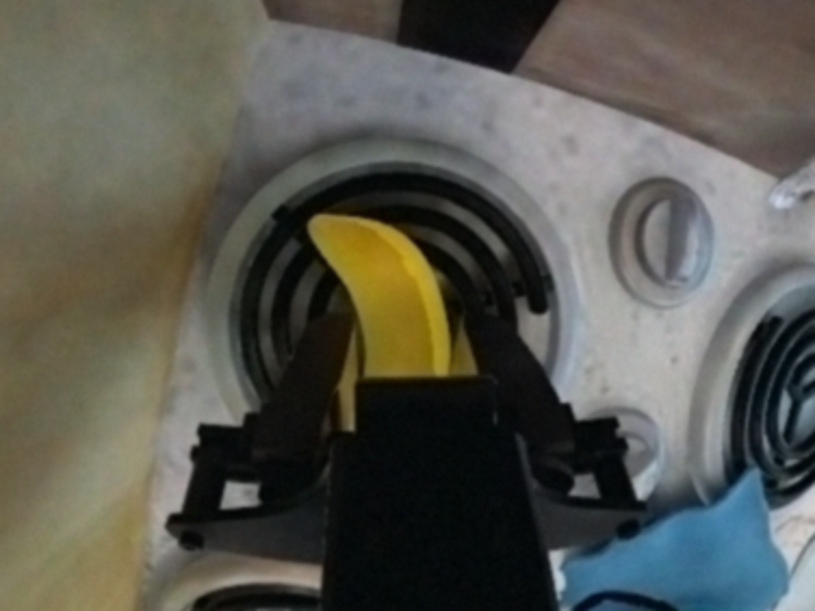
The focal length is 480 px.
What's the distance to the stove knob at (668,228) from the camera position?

6.4in from the camera.

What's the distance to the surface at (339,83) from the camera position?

7.0in from the camera.

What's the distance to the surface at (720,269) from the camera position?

6.8in from the camera.

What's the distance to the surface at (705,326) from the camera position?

6.7in from the camera.

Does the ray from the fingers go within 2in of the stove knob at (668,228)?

Nope.

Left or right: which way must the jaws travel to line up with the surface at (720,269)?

I'd say right.

